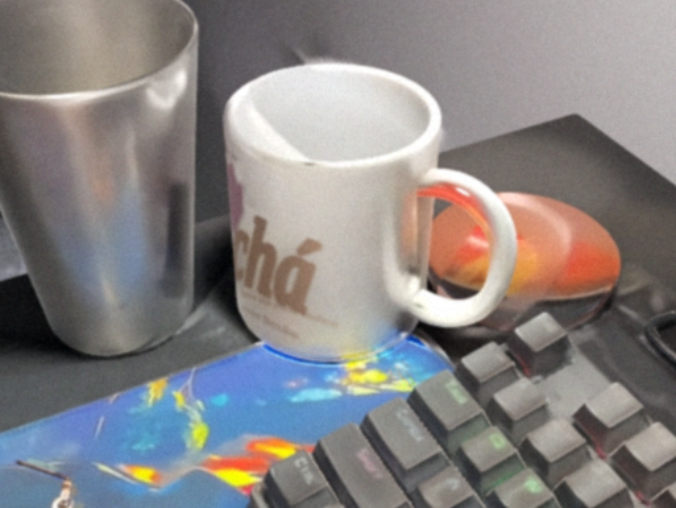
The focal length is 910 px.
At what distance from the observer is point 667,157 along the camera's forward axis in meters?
0.508

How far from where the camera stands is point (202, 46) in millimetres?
1281

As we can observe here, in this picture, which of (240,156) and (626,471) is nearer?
(626,471)

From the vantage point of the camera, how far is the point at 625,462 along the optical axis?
285 mm

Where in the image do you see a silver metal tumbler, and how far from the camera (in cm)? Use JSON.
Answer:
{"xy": [78, 126], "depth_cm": 29.6}

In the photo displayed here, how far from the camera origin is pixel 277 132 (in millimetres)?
390

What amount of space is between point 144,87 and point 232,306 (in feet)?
0.440

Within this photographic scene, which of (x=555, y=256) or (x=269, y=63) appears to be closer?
(x=555, y=256)

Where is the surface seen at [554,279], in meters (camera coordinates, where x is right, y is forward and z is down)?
(0.095, 0.402, 0.011)

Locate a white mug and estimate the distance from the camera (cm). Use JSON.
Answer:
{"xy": [327, 189], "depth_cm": 32.3}

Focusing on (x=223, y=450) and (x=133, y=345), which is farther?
(x=133, y=345)

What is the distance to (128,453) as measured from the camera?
0.339m

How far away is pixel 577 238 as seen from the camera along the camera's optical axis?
16.72 inches

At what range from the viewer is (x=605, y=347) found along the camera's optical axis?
38.8cm

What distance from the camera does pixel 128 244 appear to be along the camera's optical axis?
339 millimetres

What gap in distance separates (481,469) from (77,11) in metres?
0.234

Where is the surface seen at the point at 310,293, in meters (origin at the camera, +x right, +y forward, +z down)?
(-0.011, 0.352, 0.015)

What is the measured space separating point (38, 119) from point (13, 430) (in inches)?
5.05

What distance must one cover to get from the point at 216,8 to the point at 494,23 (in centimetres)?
63.0
